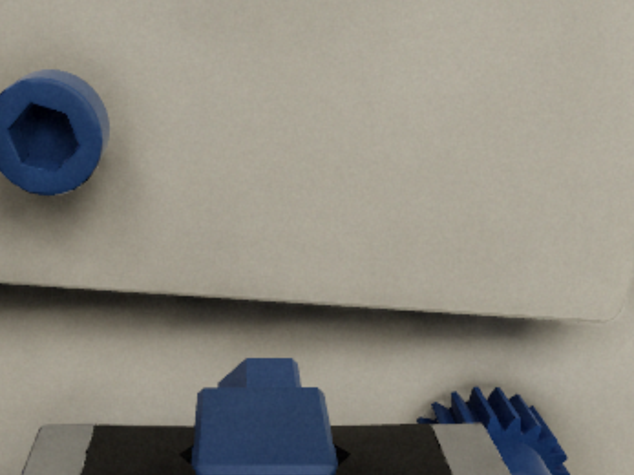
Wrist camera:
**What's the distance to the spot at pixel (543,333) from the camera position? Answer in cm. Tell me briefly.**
The estimated depth of the spot at pixel (543,333) from the camera is 14.3 cm.

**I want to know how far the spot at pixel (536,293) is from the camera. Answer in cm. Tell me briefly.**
The distance from the camera to the spot at pixel (536,293) is 12.6 cm.

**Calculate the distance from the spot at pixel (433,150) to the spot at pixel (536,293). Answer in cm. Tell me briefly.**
From the spot at pixel (433,150) to the spot at pixel (536,293) it is 2.4 cm.

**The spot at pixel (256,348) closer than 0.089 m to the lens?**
No.

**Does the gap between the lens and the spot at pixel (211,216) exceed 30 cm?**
No.

